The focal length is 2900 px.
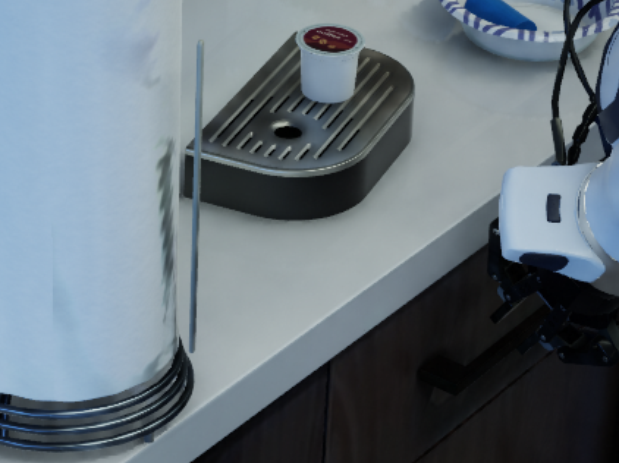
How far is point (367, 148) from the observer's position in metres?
2.053

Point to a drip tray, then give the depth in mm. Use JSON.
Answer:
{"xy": [254, 197], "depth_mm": 2036}

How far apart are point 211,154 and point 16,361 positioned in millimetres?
328

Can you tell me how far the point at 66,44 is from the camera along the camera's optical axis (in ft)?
5.417

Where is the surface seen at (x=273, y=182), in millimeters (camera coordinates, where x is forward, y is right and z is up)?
(2026, -25, 34)

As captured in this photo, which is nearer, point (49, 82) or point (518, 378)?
point (49, 82)

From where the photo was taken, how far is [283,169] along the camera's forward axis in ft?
6.633

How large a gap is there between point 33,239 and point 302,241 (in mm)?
348

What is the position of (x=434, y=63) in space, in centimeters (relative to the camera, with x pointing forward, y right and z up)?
(225.2, 9.7, 13.1)

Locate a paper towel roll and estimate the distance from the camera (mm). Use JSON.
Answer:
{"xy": [62, 91], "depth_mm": 1666}

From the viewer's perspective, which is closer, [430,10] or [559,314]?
[559,314]

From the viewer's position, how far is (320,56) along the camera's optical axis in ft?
6.826

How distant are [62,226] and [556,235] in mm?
380

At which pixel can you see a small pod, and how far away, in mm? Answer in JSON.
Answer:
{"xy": [319, 76], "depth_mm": 2092}

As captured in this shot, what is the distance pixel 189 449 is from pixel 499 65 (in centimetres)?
53.2

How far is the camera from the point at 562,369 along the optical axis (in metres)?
2.311

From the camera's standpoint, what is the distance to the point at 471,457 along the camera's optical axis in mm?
2228

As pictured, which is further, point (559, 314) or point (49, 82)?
point (559, 314)

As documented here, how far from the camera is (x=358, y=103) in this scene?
82.95 inches

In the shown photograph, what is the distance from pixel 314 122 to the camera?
2.080 meters

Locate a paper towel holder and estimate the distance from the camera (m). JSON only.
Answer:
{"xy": [182, 364], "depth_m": 1.846}
